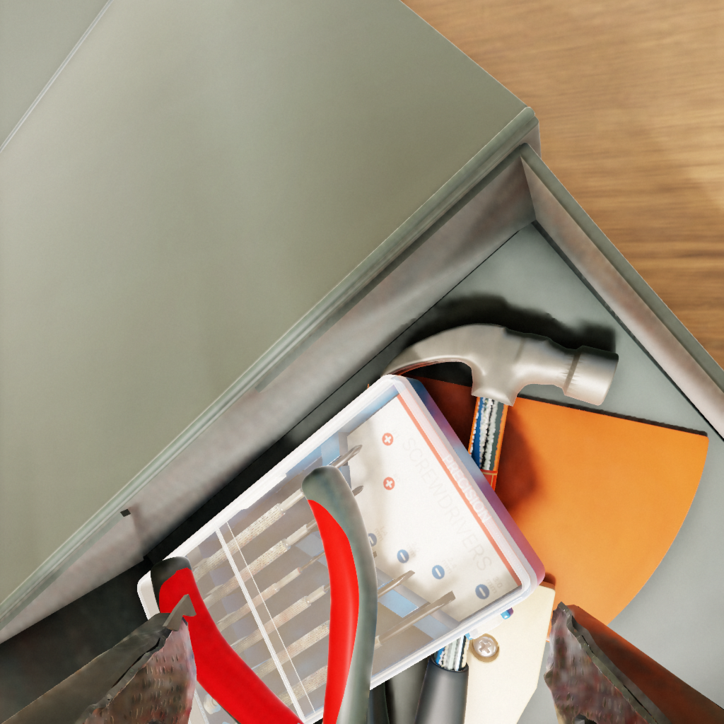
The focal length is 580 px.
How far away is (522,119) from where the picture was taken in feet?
0.336

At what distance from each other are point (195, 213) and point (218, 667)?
0.434ft

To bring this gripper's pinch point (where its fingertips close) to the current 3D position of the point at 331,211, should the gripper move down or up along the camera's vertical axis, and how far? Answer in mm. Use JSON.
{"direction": "up", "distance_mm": 76}

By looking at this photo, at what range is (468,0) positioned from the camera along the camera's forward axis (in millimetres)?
183

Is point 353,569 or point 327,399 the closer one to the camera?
point 353,569

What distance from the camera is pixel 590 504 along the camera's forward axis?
0.569ft

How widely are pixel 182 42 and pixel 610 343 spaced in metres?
0.159

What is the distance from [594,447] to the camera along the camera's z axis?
6.85 inches

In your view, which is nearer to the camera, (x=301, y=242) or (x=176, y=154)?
(x=301, y=242)

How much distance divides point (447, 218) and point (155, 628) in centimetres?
8.5

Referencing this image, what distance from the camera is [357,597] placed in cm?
15.3

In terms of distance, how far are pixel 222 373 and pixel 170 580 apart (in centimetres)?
9.5

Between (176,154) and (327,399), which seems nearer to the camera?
(176,154)

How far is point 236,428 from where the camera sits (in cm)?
14.8

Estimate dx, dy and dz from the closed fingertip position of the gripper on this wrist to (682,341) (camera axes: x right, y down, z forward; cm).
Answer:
(5.4, -4.8, 0.9)

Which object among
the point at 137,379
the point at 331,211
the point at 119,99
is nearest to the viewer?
the point at 331,211

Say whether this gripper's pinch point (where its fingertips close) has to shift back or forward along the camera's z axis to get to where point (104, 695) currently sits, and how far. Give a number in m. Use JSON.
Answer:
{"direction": "back", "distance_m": 0.026}

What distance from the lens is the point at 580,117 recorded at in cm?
17.6

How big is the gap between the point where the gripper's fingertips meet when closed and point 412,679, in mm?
129

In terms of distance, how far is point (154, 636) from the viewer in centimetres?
8.0

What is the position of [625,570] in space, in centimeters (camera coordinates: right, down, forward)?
(7.7, 6.1, 17.0)

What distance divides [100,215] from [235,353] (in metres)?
0.084

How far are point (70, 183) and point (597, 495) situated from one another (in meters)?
0.196

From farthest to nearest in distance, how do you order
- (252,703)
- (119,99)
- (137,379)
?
(119,99)
(252,703)
(137,379)

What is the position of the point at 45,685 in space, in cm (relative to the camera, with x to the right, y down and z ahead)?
(-9.4, 9.6, 17.3)

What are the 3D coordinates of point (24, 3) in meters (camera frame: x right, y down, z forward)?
(-0.134, -0.142, 0.230)

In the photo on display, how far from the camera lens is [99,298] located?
163 mm
